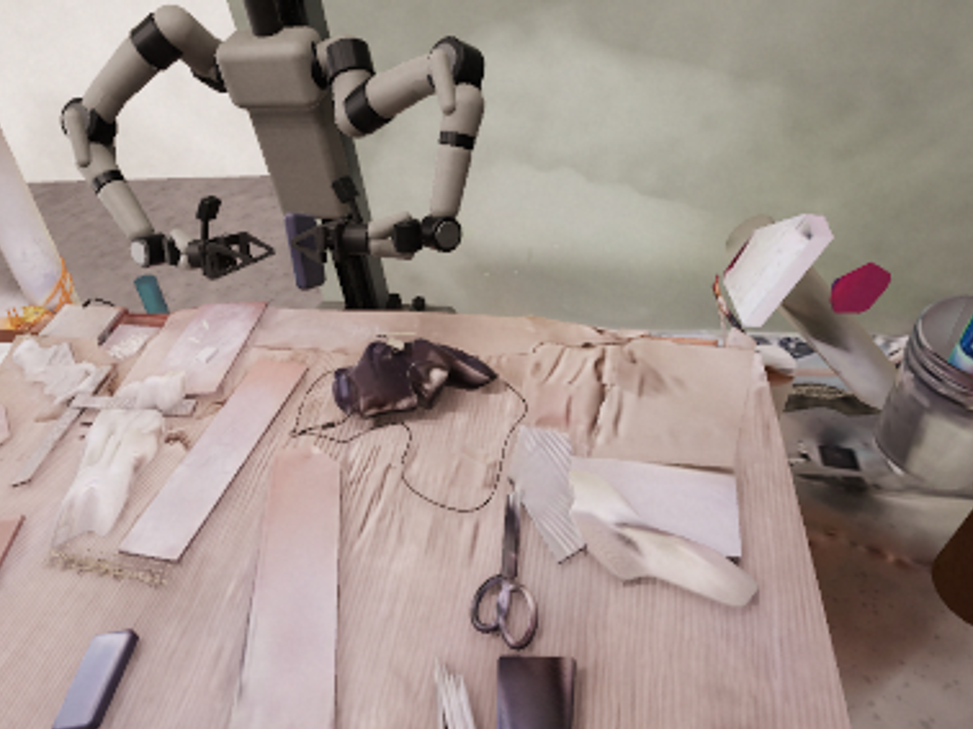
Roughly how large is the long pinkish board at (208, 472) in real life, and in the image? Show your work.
Physical size: about 44.6 cm
Opposite edges: (146, 558), (290, 363)
Size in the image = sqrt((290 - 146)^2 + (558 - 363)^2) = 242 px
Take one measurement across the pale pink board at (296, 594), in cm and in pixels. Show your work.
Physical size: about 12.9 cm
Opposite edges: (252, 591), (339, 597)
Size in the image = sqrt((339 - 252)^2 + (597 - 591)^2) = 87 px
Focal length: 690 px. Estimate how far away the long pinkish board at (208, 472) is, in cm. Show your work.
Distance = focal length * physical size / size in the image = 690 * 44.6 / 242 = 127.2 cm
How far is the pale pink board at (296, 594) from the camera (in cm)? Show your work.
Distance = focal length * physical size / size in the image = 690 * 12.9 / 87 = 102.3 cm
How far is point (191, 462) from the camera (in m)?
1.19
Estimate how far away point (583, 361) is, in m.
1.31
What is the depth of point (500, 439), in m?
1.17
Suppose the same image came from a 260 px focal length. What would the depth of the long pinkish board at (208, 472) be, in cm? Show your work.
Distance = focal length * physical size / size in the image = 260 * 44.6 / 242 = 47.9 cm
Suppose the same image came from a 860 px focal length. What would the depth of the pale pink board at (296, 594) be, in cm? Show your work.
Distance = focal length * physical size / size in the image = 860 * 12.9 / 87 = 127.5 cm
